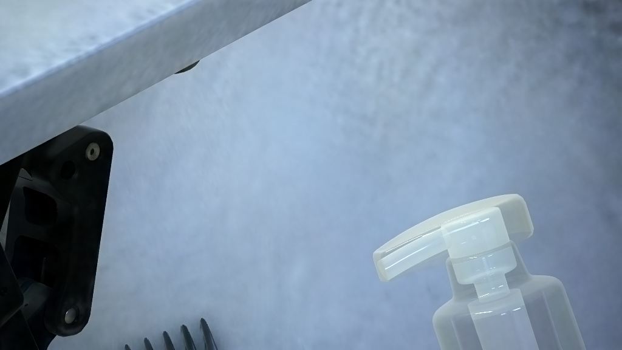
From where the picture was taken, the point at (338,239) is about 693 mm away.
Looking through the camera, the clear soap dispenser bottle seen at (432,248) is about 392 mm away.
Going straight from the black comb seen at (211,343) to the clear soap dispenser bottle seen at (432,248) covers 283 mm.
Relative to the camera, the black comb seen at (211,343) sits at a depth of 663 mm.
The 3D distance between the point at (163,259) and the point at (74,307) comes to 190 mm.
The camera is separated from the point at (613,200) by 744 mm.
